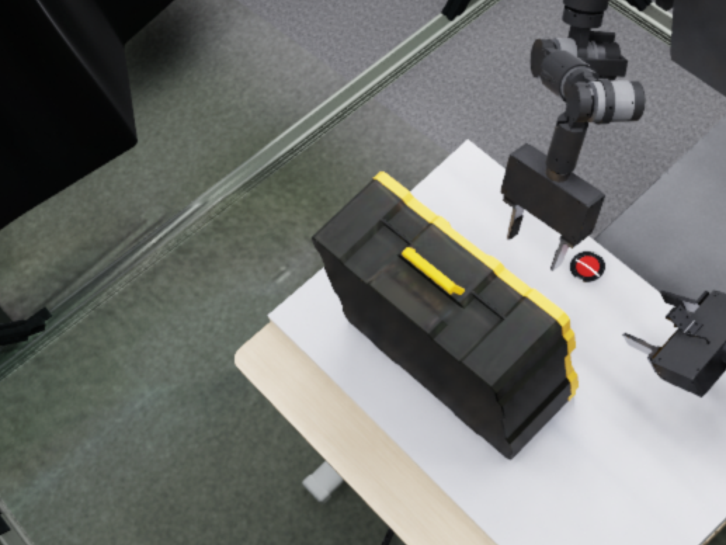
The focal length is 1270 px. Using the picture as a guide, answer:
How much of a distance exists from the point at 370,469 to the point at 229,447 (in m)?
0.816

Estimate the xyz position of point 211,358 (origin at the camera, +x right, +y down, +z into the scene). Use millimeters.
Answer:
(-356, 203, 2983)

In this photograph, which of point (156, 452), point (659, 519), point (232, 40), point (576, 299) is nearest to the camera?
point (659, 519)

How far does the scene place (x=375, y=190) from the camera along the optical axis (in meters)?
1.977

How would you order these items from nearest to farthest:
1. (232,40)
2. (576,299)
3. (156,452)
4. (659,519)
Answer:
(659,519) → (576,299) → (156,452) → (232,40)

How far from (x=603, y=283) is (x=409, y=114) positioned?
114.5 centimetres

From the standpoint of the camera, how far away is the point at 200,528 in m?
2.792

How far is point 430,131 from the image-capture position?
10.406ft

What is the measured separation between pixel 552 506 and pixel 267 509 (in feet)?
3.069

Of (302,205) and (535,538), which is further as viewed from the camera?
(302,205)

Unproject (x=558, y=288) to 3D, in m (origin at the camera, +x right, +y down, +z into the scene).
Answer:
(0.335, 0.028, 2.190)

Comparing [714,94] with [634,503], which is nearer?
[634,503]

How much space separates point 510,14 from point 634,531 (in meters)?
1.697

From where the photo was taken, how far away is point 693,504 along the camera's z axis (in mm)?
1978

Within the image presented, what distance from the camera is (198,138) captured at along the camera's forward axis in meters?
3.288

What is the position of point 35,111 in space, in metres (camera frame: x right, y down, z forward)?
(-0.792, -0.389, 3.069)

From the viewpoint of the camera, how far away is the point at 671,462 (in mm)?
2015

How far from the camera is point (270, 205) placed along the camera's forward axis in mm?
3153

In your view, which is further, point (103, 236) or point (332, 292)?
point (103, 236)

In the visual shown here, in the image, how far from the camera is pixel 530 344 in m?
1.812

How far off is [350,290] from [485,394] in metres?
0.304

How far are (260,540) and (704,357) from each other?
1.223m

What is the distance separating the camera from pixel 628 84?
1866 millimetres
